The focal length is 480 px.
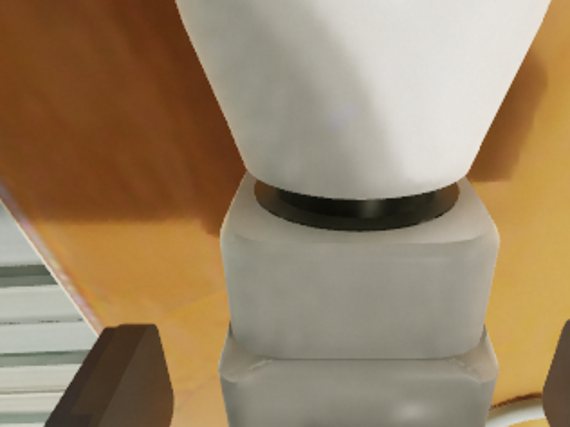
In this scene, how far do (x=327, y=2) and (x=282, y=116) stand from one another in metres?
0.013

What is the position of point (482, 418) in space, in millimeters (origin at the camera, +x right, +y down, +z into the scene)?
(29, 30, 66)

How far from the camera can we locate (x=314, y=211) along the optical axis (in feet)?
0.216

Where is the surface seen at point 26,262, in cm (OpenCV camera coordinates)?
(-7.8, 1.6, 15.6)

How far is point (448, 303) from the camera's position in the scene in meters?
0.060

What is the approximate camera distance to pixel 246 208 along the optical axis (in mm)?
70

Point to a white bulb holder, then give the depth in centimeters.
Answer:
[361, 345], 6.4 centimeters

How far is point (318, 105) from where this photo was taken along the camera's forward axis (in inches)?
2.03

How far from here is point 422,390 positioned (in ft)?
0.208

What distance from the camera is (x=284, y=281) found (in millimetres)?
61

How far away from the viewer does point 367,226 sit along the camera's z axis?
62mm

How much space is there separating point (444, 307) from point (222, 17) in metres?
0.042

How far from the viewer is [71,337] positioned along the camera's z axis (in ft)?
0.592

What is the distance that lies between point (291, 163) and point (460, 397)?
4.0cm
